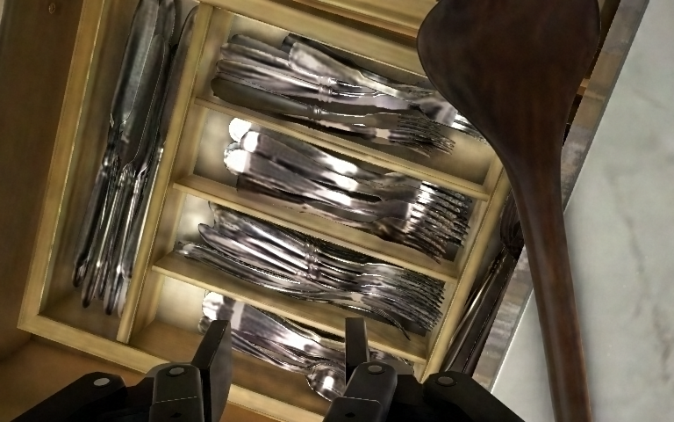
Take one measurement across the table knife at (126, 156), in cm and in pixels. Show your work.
True span ≈ 22.7 cm
Endpoints: (84, 307), (161, 33)
Span in the image = √((161 - 84)² + (307 - 33)²) = 285 px
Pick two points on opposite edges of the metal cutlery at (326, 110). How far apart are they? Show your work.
True span ≈ 17.2 cm
Endpoints: (211, 88), (439, 133)
Span in the image = √((439 - 211)² + (133 - 88)²) = 232 px
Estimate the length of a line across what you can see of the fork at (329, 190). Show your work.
True span ≈ 17.9 cm
Endpoints: (226, 158), (450, 229)
Span in the image = √((450 - 226)² + (229 - 158)²) = 235 px
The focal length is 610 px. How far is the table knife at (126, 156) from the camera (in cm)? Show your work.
Depth = focal length · true span / span in the image = 610 · 22.7 / 285 = 48.6 cm
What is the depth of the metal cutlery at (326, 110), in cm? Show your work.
Depth = focal length · true span / span in the image = 610 · 17.2 / 232 = 45.2 cm
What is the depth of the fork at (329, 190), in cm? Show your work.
Depth = focal length · true span / span in the image = 610 · 17.9 / 235 = 46.5 cm
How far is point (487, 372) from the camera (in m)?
0.308
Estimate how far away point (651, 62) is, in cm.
25.9
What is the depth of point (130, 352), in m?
0.469
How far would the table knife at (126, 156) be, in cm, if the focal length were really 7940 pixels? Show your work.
Depth = focal length · true span / span in the image = 7940 · 22.7 / 285 = 632.4 cm
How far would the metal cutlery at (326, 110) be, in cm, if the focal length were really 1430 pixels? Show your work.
Depth = focal length · true span / span in the image = 1430 · 17.2 / 232 = 106.0 cm
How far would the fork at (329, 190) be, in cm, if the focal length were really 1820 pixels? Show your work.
Depth = focal length · true span / span in the image = 1820 · 17.9 / 235 = 138.6 cm
